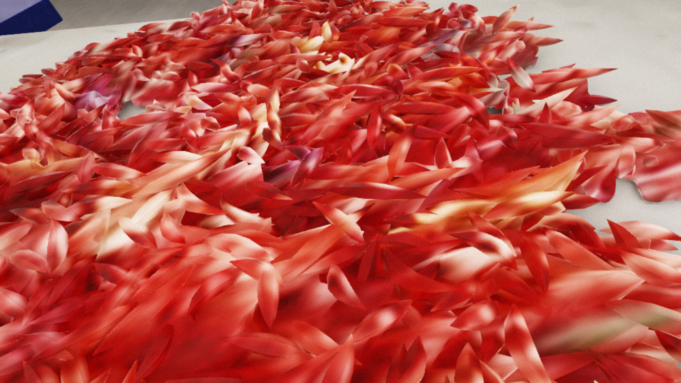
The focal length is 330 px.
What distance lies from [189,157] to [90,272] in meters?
0.040

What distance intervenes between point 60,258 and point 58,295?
12 mm

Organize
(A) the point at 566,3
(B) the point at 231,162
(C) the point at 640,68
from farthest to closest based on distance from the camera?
(A) the point at 566,3 → (C) the point at 640,68 → (B) the point at 231,162

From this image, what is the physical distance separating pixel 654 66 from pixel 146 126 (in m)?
0.210

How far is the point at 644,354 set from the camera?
0.068 meters

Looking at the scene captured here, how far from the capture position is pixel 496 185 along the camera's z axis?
0.086m

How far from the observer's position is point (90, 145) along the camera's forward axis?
4.85 inches

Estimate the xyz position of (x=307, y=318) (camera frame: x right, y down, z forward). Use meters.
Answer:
(-0.007, 0.027, 0.072)

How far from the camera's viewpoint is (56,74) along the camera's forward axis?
0.556 ft

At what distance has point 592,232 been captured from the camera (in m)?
0.081

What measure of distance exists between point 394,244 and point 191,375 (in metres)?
0.051

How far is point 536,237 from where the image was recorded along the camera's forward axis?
7.9cm

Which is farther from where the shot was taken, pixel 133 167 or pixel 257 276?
pixel 133 167

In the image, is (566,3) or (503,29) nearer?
(503,29)

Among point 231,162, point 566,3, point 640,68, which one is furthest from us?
point 566,3

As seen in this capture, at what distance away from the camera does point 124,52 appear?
170mm

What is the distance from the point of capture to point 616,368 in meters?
0.062

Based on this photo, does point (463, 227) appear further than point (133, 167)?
No

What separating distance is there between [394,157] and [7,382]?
0.333 feet

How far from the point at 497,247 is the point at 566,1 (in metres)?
0.197

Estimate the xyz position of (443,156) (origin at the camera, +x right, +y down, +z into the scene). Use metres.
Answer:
(0.026, -0.009, 0.085)

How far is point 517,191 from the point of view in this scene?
0.080m

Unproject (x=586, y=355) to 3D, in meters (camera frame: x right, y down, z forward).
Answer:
(0.047, 0.032, 0.064)
